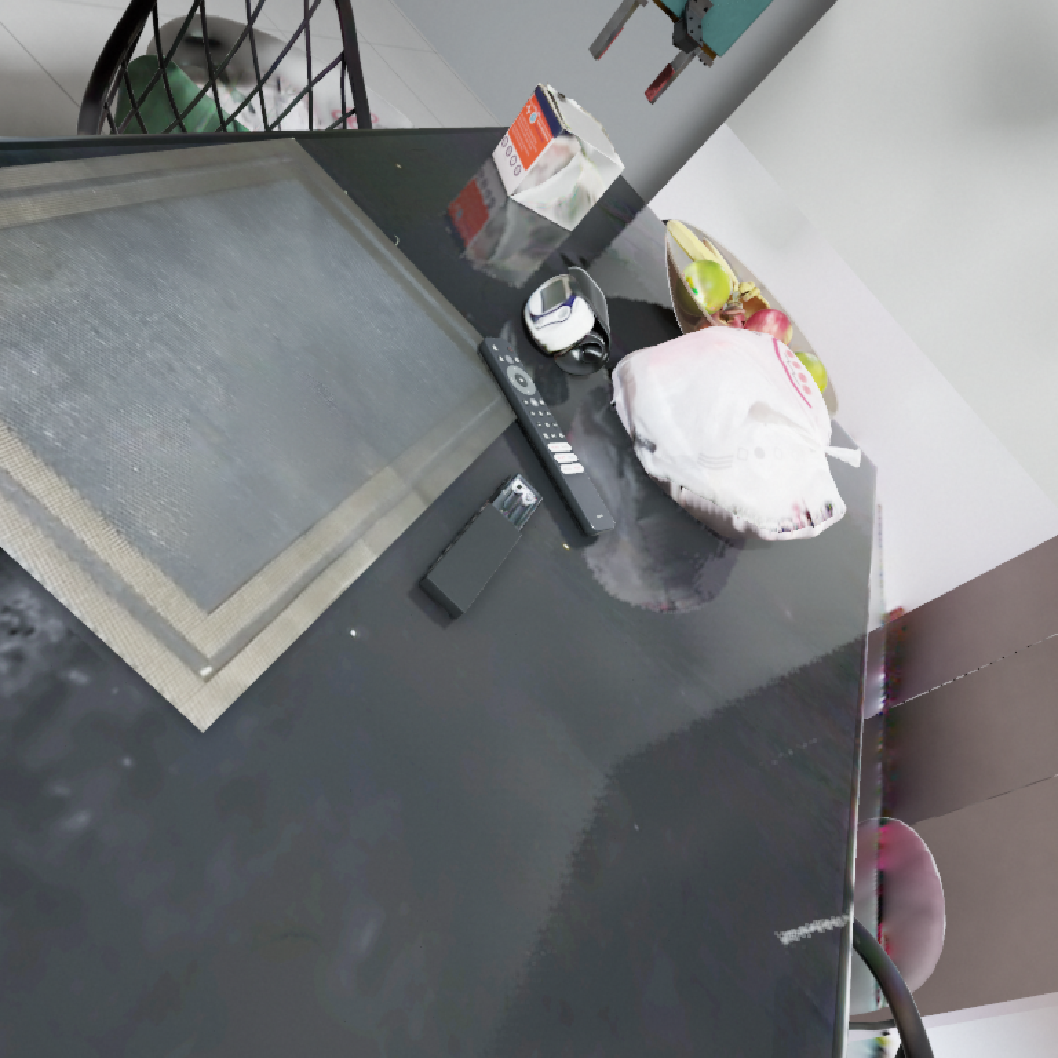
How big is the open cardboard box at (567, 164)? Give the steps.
Physical size ≈ 14.1 cm
Opposite edges: (509, 127), (606, 190)
Size in the image = √((606 − 509)² + (190 − 127)²) = 116 px
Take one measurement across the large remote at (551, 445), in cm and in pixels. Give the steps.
Physical size ≈ 20.4 cm
Opposite edges: (490, 337), (601, 533)
Size in the image = √((601 − 490)² + (533 − 337)²) = 225 px
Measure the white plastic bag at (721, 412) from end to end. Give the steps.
Physical size ≈ 23.8 cm
Opposite edges: (672, 339), (806, 538)
Size in the image = √((806 − 672)² + (538 − 339)²) = 240 px
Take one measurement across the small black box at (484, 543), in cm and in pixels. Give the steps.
Physical size ≈ 3.5 cm
Opposite edges: (465, 527), (504, 560)
Size in the image = √((504 − 465)² + (560 − 527)²) = 51 px
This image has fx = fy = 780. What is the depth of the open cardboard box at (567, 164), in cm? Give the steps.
Depth = focal length × physical size ÷ size in the image = 780 × 14.1 ÷ 116 = 94.8 cm
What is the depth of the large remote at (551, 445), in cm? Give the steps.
Depth = focal length × physical size ÷ size in the image = 780 × 20.4 ÷ 225 = 70.7 cm
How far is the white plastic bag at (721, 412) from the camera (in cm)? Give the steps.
Depth = focal length × physical size ÷ size in the image = 780 × 23.8 ÷ 240 = 77.3 cm
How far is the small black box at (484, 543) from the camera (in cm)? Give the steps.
Depth = focal length × physical size ÷ size in the image = 780 × 3.5 ÷ 51 = 53.5 cm
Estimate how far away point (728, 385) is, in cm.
74.0
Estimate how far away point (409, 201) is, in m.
0.783
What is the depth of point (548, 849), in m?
0.454
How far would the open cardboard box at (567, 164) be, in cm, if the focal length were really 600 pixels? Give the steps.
Depth = focal length × physical size ÷ size in the image = 600 × 14.1 ÷ 116 = 72.9 cm
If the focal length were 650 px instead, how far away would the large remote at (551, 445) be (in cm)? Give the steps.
Depth = focal length × physical size ÷ size in the image = 650 × 20.4 ÷ 225 = 58.9 cm
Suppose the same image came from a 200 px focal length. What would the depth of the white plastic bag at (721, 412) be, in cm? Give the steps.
Depth = focal length × physical size ÷ size in the image = 200 × 23.8 ÷ 240 = 19.8 cm
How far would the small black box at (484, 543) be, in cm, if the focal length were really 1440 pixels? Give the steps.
Depth = focal length × physical size ÷ size in the image = 1440 × 3.5 ÷ 51 = 98.8 cm
